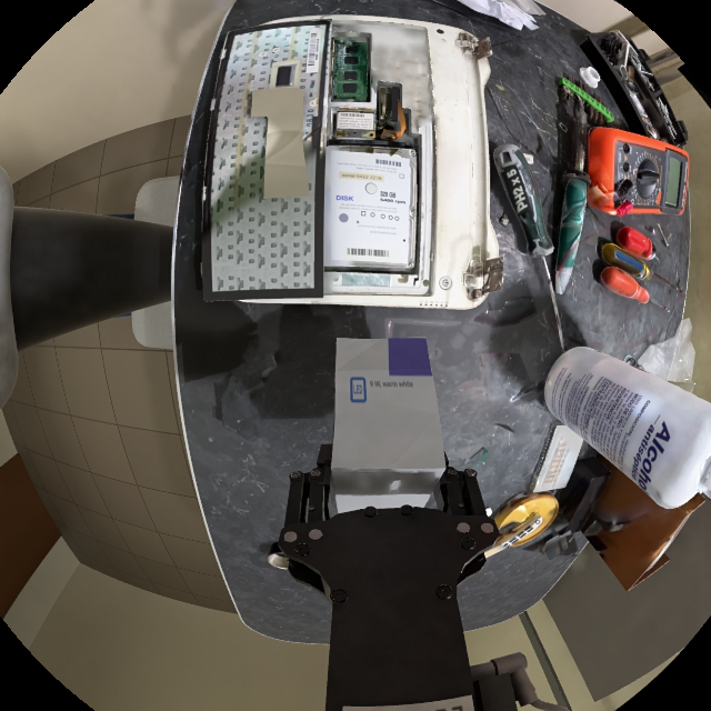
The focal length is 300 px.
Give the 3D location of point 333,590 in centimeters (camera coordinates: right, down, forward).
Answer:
(-0.7, 8.0, 8.2)

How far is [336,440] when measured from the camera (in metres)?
0.142

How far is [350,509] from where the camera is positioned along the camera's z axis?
172 millimetres

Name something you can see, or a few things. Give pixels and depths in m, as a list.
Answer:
- white alcohol bottle [611,418]: 0.180 m
- yellow screwdriver [629,263]: 0.228 m
- green grey screwdriver [507,166]: 0.194 m
- grey cardboard box [376,417]: 0.151 m
- flat patterned panel [260,208]: 0.195 m

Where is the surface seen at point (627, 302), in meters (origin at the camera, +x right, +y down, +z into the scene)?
(0.332, -0.065, 0.262)

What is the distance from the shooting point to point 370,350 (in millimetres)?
185

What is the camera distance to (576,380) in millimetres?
233

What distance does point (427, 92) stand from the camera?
0.579 feet

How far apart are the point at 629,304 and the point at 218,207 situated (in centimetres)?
44.9

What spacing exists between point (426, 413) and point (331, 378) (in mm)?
130

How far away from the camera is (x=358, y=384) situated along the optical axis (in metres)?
0.166

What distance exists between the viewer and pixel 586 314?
0.865 feet

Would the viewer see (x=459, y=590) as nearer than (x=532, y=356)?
No

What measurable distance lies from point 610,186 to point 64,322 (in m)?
0.525

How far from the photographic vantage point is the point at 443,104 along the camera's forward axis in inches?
6.95

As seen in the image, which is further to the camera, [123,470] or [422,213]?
[123,470]

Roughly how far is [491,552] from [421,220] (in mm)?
400

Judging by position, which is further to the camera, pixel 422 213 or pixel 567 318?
pixel 567 318
